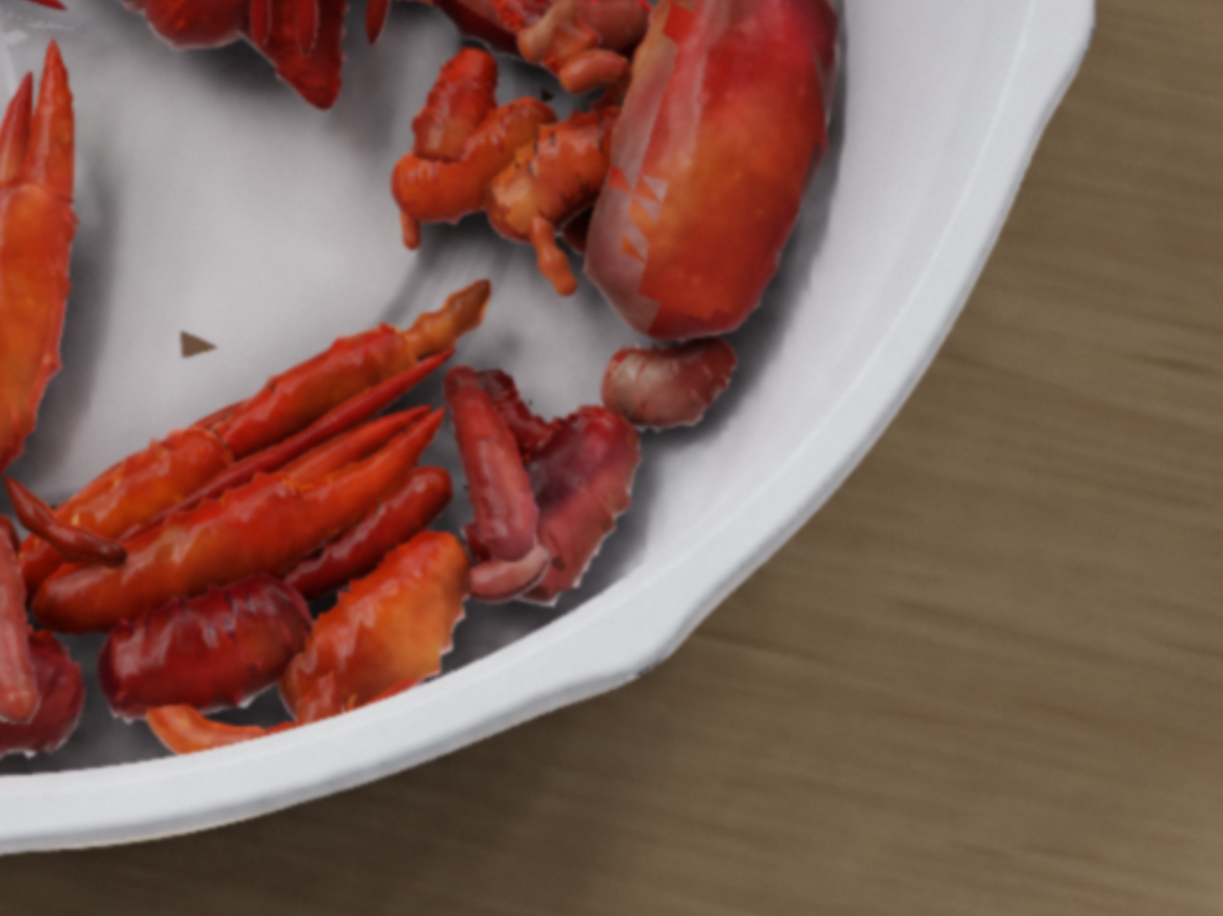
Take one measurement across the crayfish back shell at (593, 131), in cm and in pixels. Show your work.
Real span ≈ 4.6 cm
Opposite edges: (441, 67), (797, 217)
Span in the image = sqrt((797 - 441)^2 + (217 - 67)^2) = 386 px
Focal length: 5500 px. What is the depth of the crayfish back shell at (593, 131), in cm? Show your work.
Distance from the camera = focal length * real span / span in the image = 5500 * 4.6 / 386 = 65.5 cm
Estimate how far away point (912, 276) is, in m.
0.557
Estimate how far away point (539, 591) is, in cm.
63.0
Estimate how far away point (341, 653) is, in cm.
62.4
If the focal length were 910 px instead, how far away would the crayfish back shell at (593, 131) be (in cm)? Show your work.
Distance from the camera = focal length * real span / span in the image = 910 * 4.6 / 386 = 10.8 cm
